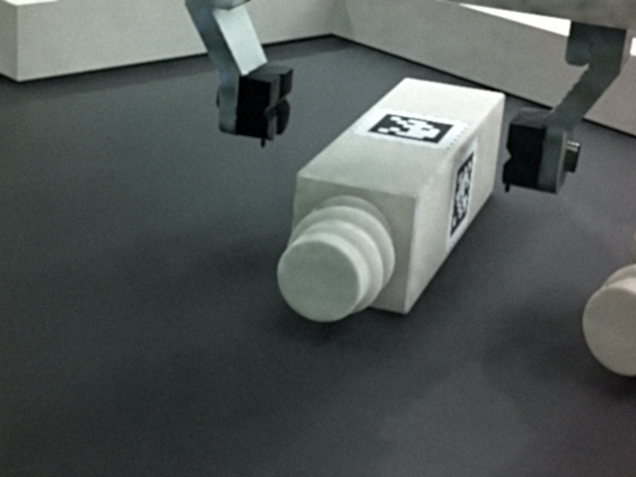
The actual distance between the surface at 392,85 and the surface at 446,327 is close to 21.3 centimetres.
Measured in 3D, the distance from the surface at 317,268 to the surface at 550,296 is 7.5 centimetres.
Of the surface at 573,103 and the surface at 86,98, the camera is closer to the surface at 573,103.
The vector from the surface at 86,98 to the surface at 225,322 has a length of 18.3 centimetres.
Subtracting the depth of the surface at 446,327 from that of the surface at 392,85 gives 19.7 centimetres.
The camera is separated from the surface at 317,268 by 32.0 centimetres.
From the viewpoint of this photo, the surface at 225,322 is 33.5 centimetres away.
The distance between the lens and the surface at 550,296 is 36.4 centimetres.
